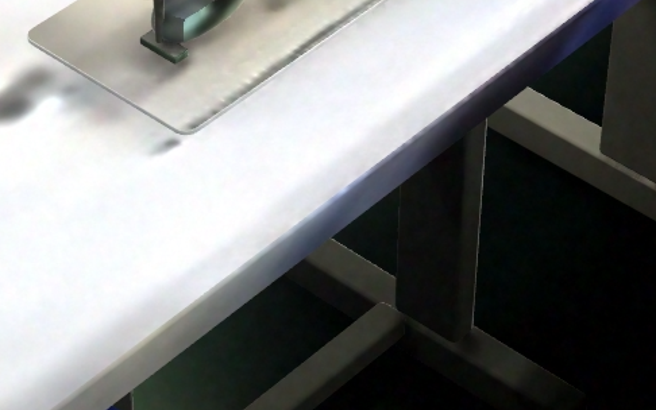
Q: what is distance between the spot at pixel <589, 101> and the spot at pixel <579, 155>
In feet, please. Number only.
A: 0.5
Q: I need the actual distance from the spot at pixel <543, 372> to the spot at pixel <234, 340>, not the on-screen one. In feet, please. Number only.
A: 1.2
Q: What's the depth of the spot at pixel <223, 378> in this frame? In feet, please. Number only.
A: 9.3
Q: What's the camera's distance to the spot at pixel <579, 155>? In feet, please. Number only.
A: 10.0
